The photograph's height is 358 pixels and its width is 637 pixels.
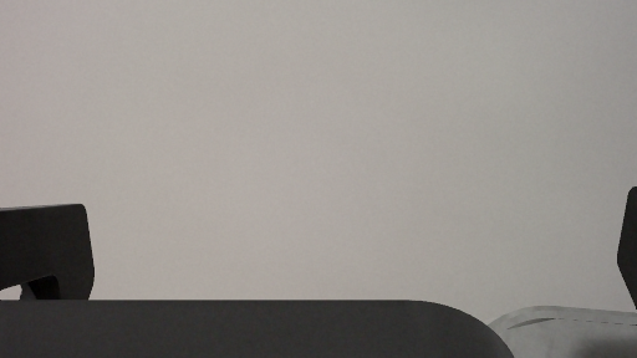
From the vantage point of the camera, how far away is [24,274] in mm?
87

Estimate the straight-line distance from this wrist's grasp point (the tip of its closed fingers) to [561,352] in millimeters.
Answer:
241

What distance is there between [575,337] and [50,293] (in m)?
0.278

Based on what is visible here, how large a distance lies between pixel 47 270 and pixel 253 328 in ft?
0.243

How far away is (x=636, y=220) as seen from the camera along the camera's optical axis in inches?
4.19

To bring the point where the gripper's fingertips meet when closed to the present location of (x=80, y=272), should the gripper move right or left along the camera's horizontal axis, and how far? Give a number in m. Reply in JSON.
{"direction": "left", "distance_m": 0.045}

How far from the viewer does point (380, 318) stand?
0.029 meters

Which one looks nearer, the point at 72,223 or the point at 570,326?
the point at 72,223

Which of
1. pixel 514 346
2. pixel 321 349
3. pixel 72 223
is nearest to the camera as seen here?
pixel 321 349

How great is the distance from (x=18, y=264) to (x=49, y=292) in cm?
1.4

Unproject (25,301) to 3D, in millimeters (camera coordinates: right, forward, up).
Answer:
(-13, 31, -6)

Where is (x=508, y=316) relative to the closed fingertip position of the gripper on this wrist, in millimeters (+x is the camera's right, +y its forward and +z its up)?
(85, 208, -57)

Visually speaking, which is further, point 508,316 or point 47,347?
point 508,316

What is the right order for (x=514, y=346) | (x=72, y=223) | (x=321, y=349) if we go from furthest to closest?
1. (x=514, y=346)
2. (x=72, y=223)
3. (x=321, y=349)

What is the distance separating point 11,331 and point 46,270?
6.9cm

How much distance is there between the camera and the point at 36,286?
98 millimetres

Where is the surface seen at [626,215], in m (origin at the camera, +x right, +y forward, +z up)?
(0.051, 0.110, -0.006)

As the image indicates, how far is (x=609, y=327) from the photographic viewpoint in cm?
31.8

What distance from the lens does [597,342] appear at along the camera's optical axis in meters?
0.316

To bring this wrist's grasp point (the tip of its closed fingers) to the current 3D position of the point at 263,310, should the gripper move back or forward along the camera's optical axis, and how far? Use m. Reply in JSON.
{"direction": "back", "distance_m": 0.082}

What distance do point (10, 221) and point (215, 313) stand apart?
64mm

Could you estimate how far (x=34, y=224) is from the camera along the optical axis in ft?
0.295

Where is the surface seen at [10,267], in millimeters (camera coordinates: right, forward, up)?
(-39, 84, -11)

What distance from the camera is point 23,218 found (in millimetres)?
87

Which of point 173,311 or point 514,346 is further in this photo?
point 514,346

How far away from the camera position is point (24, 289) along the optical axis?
98 millimetres

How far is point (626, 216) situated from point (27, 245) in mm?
92
